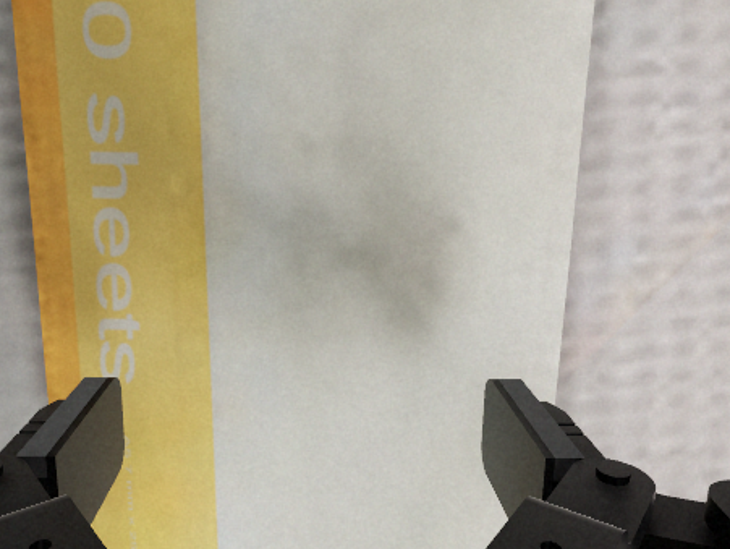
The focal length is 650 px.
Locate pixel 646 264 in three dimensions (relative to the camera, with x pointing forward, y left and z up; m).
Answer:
(0.194, -0.080, 0.003)

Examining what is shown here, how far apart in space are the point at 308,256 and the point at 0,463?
97 millimetres

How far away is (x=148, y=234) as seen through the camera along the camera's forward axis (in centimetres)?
17.4

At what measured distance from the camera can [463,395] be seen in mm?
192

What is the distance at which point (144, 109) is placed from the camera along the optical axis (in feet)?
0.543

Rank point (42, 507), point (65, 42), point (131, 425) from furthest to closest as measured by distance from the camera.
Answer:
point (131, 425) → point (65, 42) → point (42, 507)

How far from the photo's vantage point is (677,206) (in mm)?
191

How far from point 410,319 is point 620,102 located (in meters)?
0.082

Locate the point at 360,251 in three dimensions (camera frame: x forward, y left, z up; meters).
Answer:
(0.179, 0.002, 0.006)

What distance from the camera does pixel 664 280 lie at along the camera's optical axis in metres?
0.196

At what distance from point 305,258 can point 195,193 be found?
35 mm

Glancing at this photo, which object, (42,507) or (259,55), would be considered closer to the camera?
(42,507)

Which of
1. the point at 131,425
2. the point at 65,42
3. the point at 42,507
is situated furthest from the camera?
the point at 131,425

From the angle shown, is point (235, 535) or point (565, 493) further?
point (235, 535)

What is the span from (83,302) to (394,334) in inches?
3.45

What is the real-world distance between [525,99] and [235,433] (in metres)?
0.123

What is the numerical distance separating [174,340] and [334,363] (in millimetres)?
46

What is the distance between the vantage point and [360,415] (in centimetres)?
19.1

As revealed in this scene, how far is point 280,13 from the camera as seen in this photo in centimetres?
16.2

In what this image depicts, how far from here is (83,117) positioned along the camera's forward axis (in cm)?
16.5

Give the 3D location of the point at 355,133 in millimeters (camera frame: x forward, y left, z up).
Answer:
(171, 3, 37)

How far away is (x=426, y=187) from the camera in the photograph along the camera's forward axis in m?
0.176

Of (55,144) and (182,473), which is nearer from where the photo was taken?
(55,144)
